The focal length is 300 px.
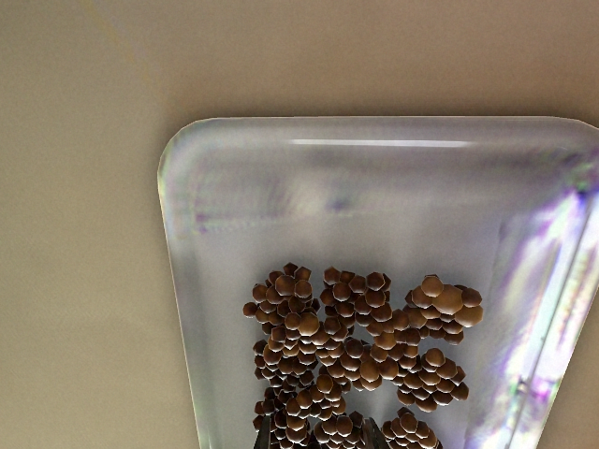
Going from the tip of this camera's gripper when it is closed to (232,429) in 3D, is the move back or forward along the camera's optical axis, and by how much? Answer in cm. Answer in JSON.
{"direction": "forward", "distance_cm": 3.8}

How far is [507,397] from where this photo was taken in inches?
4.63

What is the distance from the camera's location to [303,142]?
9.6cm

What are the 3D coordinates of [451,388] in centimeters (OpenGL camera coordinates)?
(5.3, -5.8, -10.9)

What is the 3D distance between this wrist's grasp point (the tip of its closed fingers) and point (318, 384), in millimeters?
12

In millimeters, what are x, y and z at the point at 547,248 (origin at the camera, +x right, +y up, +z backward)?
(76, -7, -97)

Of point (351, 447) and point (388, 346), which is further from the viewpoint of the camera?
point (351, 447)

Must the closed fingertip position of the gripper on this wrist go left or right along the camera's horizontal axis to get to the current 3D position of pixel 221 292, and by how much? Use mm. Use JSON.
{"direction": "left", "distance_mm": 39}

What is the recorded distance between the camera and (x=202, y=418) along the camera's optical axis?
0.489 ft

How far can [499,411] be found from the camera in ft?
0.395

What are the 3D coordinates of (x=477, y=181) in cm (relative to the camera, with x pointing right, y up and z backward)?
(5.3, 1.3, -9.4)

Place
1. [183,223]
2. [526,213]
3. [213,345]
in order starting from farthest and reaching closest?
[213,345], [183,223], [526,213]

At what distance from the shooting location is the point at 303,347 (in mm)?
110

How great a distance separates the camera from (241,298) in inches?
4.88

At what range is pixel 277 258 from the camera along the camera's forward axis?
4.51 inches

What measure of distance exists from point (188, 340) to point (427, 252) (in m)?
0.105

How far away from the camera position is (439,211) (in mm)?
99

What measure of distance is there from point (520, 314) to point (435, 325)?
0.095 feet

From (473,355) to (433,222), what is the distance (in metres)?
0.055

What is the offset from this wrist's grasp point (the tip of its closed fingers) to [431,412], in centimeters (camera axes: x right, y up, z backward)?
(4.7, -0.4, -1.2)

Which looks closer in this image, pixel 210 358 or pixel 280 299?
pixel 280 299

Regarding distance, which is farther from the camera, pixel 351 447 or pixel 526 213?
pixel 351 447

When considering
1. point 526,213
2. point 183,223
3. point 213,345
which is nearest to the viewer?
point 526,213

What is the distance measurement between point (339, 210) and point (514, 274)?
6.0 cm

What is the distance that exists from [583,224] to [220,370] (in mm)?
146

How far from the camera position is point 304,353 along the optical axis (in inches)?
4.37
